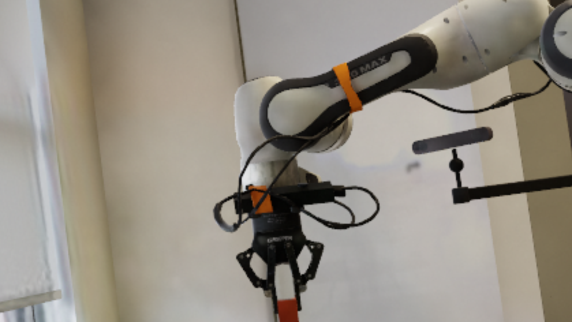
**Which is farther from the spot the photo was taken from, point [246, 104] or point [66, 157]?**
point [66, 157]

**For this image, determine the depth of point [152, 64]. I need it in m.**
2.87

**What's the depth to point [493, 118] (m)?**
2.62

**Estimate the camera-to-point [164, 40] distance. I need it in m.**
2.87

